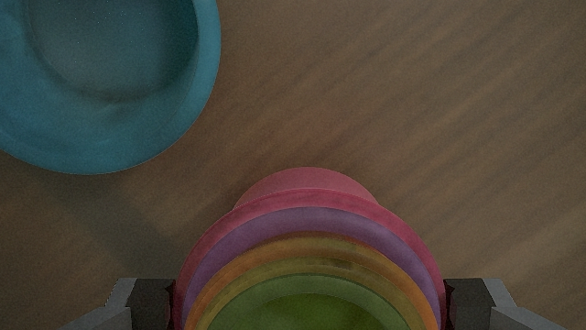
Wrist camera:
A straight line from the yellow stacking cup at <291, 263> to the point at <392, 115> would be 9 cm long.
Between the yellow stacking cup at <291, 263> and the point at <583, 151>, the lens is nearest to the yellow stacking cup at <291, 263>.
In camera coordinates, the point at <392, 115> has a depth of 23 cm.
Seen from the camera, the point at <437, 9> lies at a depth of 22 cm.
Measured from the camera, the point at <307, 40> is 22 cm away.
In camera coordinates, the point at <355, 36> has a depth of 22 cm.
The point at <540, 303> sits 26 cm from the camera.
